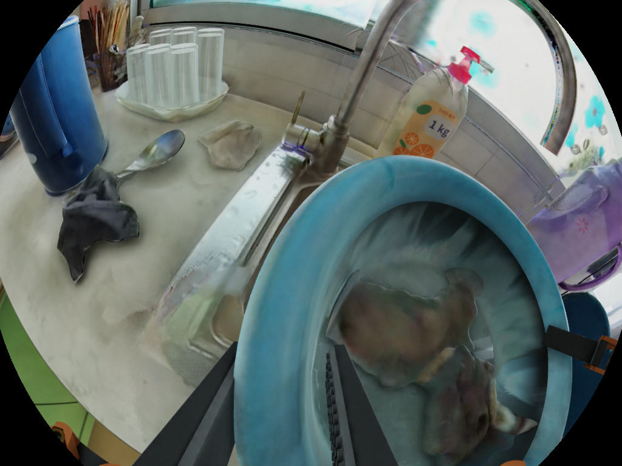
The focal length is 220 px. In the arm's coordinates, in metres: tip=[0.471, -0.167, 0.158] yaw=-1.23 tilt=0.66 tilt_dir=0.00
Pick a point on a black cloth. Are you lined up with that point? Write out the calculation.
Black cloth: at (102, 203)
Going straight down, the gripper lands at: (265, 363)
Gap right in the picture ≈ -0.212 m
Gap up in the picture ≈ 0.125 m
Picture right, in the arm's axes = (cos(yaw), sin(yaw)) = (cos(-1.23), sin(-1.23)) = (0.334, -0.942)
Picture up, in the arm's axes = (-sin(yaw), cos(yaw)) = (0.942, 0.334)
Move = gap right × picture right + gap up × picture up = -0.212 × (0.334, -0.942) + 0.125 × (0.942, 0.334) = (0.047, 0.241) m
Goal = tip + move = (0.471, -0.167) + (0.047, 0.241) = (0.518, 0.074) m
Distance to move = √(0.047² + 0.241²) = 0.246 m
Lined up (within 0.02 m)? 0.246 ≥ 0.02, so no
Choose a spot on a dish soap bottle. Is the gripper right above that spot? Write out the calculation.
Dish soap bottle: at (444, 94)
Going straight down, the gripper lands at: (265, 363)
Gap right in the picture ≈ 0.187 m
Gap up in the picture ≈ 0.296 m
Picture right, in the arm's axes = (cos(yaw), sin(yaw)) = (cos(-1.23), sin(-1.23)) = (0.334, -0.942)
Picture up, in the arm's axes = (-sin(yaw), cos(yaw)) = (0.942, 0.334)
Move = gap right × picture right + gap up × picture up = 0.187 × (0.334, -0.942) + 0.296 × (0.942, 0.334) = (0.341, -0.077) m
Goal = tip + move = (0.471, -0.167) + (0.341, -0.077) = (0.812, -0.244) m
Distance to move = √(0.341² + (-0.077)²) = 0.350 m
Lined up (within 0.02 m)? 0.350 ≥ 0.02, so no
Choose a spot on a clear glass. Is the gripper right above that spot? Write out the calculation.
Clear glass: at (184, 63)
Going straight down, the gripper lands at: (265, 363)
Gap right in the picture ≈ -0.206 m
Gap up in the picture ≈ 0.377 m
Picture right, in the arm's axes = (cos(yaw), sin(yaw)) = (cos(-1.23), sin(-1.23)) = (0.334, -0.942)
Picture up, in the arm's axes = (-sin(yaw), cos(yaw)) = (0.942, 0.334)
Move = gap right × picture right + gap up × picture up = -0.206 × (0.334, -0.942) + 0.377 × (0.942, 0.334) = (0.286, 0.320) m
Goal = tip + move = (0.471, -0.167) + (0.286, 0.320) = (0.757, 0.153) m
Distance to move = √(0.286² + 0.320²) = 0.429 m
Lined up (within 0.02 m)? 0.429 ≥ 0.02, so no
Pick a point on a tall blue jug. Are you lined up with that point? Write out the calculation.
Tall blue jug: at (83, 147)
Going straight down, the gripper lands at: (265, 363)
Gap right in the picture ≈ -0.312 m
Gap up in the picture ≈ 0.206 m
Picture right, in the arm's axes = (cos(yaw), sin(yaw)) = (cos(-1.23), sin(-1.23)) = (0.334, -0.942)
Picture up, in the arm's axes = (-sin(yaw), cos(yaw)) = (0.942, 0.334)
Move = gap right × picture right + gap up × picture up = -0.312 × (0.334, -0.942) + 0.206 × (0.942, 0.334) = (0.090, 0.363) m
Goal = tip + move = (0.471, -0.167) + (0.090, 0.363) = (0.561, 0.196) m
Distance to move = √(0.090² + 0.363²) = 0.374 m
Lined up (within 0.02 m)? 0.374 ≥ 0.02, so no
